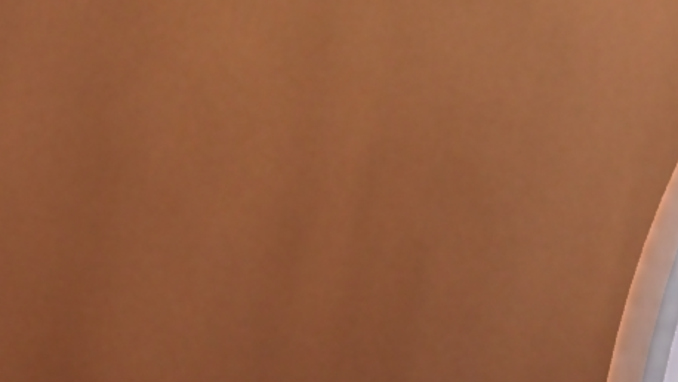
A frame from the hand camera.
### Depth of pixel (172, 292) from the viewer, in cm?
28.1

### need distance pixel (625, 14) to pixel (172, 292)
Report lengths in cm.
10.5

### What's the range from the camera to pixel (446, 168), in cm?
31.0

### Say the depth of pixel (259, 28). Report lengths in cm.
28.5

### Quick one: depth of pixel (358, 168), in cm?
29.9

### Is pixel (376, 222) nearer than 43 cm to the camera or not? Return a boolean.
true

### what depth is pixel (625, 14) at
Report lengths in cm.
33.0

